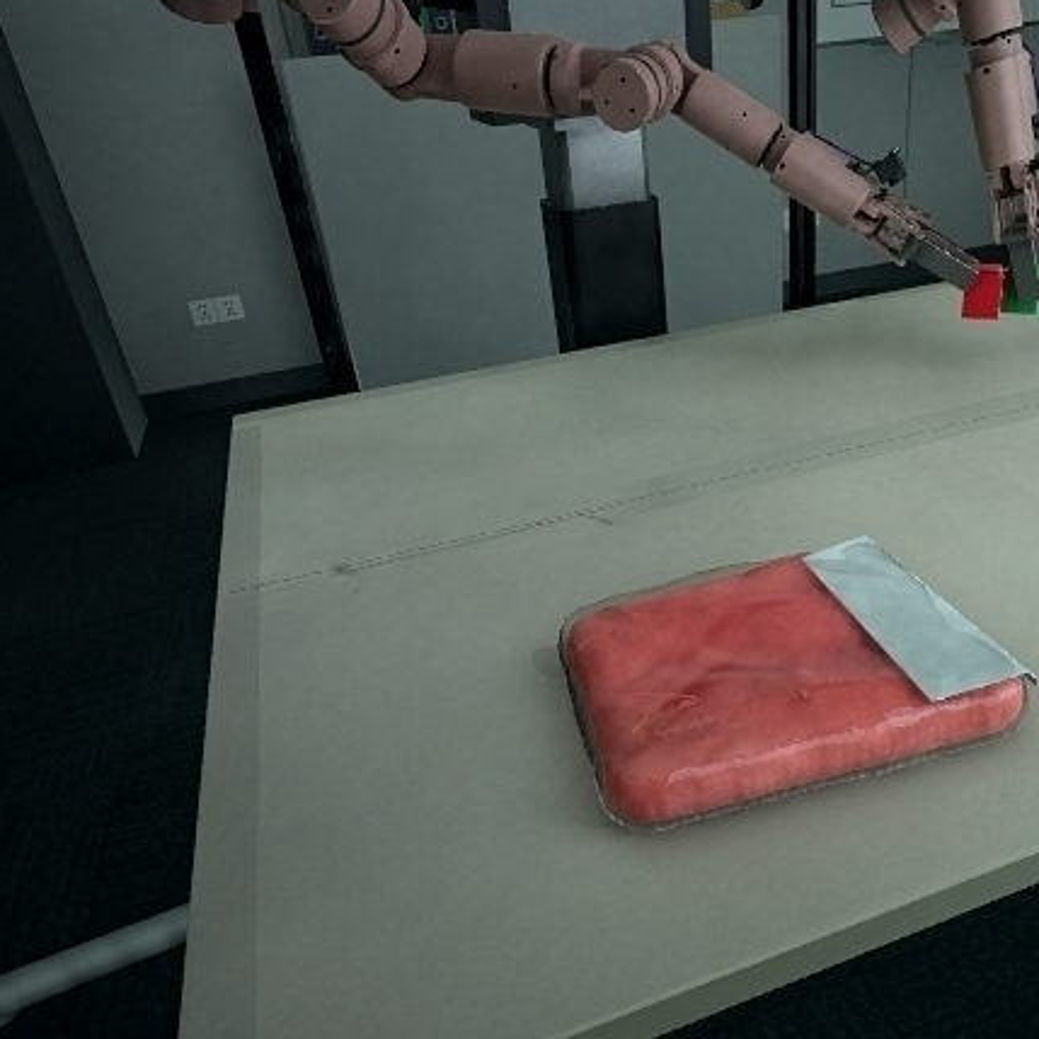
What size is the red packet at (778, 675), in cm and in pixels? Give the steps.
Actual size: about 20.4 cm
Opposite edges: (579, 727), (973, 625)
Apparent size = sqrt((973 - 579)^2 + (727 - 625)^2) = 407 px
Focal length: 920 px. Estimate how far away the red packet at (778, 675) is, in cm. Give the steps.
Distance = focal length * actual size / apparent size = 920 * 20.4 / 407 = 46.1 cm
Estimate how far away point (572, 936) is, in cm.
36.4
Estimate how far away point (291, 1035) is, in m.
0.34
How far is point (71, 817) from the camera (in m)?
1.59
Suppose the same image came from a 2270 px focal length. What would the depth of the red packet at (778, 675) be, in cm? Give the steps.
Distance = focal length * actual size / apparent size = 2270 * 20.4 / 407 = 113.8 cm
